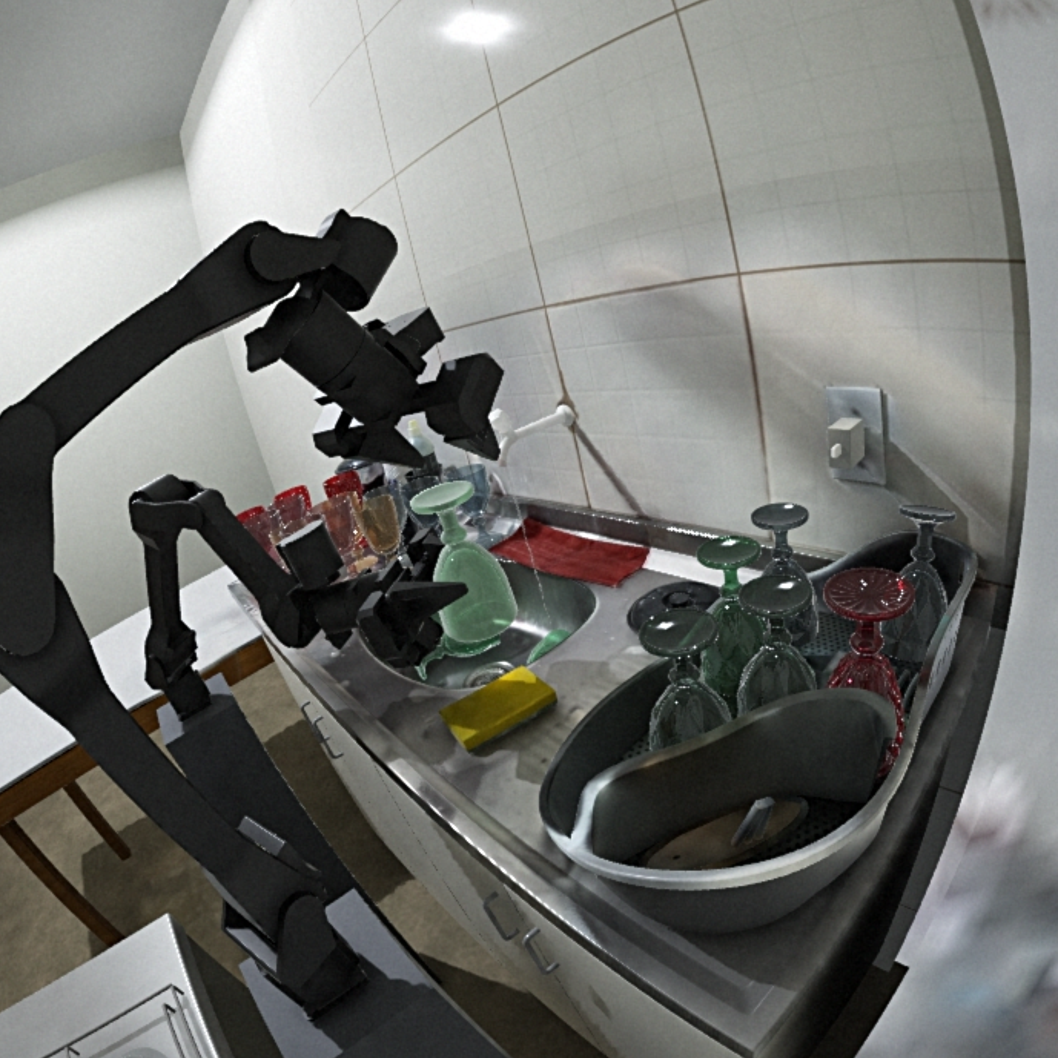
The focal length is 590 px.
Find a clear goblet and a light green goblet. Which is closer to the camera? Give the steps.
Clear goblet: at (693, 630), depth: about 45.4 cm
Light green goblet: at (487, 581), depth: about 59.0 cm
Comparison: 45.4 < 59.0
Closer to the camera: clear goblet
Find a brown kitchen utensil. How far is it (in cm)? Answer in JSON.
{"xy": [739, 834], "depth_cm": 38.6}
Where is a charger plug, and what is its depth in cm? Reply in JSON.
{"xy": [842, 450], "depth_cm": 56.9}
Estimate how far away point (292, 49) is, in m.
1.005
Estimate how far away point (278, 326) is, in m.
0.332
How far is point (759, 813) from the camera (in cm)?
36.9
